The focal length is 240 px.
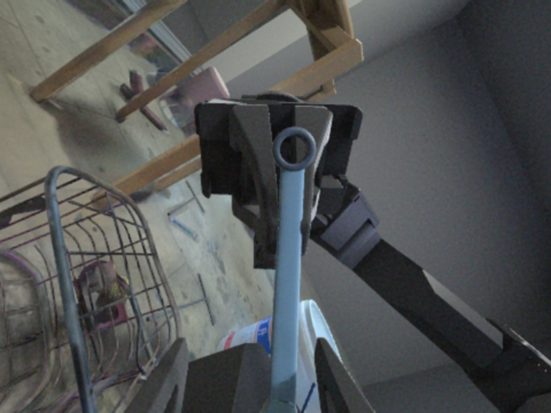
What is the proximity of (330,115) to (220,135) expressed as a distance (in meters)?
0.060

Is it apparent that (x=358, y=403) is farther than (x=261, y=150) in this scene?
No

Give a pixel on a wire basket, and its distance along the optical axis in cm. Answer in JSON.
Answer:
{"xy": [109, 314], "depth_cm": 35.5}

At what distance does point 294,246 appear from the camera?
0.270ft

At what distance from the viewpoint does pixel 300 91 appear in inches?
19.34

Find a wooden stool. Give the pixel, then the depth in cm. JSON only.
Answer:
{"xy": [327, 23], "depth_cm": 52.8}

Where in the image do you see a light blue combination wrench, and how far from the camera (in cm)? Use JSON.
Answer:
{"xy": [281, 306], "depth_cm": 8.6}

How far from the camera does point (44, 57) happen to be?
0.602 m

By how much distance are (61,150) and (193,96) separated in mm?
730

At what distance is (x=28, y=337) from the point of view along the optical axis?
1.098 feet

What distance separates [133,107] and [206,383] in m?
0.811

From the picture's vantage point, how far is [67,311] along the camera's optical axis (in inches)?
6.70

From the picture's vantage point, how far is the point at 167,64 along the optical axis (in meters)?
1.335

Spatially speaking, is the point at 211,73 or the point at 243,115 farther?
the point at 211,73

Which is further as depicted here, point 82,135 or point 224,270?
point 224,270

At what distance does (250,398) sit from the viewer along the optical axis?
0.432 metres

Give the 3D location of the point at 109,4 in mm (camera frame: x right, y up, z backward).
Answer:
(-638, 776, -874)

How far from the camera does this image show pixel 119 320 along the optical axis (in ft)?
1.162

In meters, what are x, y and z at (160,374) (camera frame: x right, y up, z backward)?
(-0.038, -0.055, -0.077)

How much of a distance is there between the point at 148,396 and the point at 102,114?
3.005 feet
